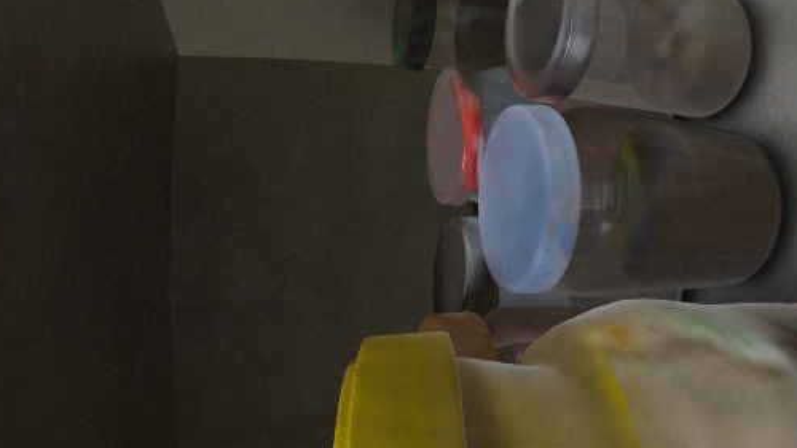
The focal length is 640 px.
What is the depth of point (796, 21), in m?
0.229
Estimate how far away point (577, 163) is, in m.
0.209
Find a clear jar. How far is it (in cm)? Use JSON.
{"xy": [700, 220], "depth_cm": 22.3}
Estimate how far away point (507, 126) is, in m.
0.240
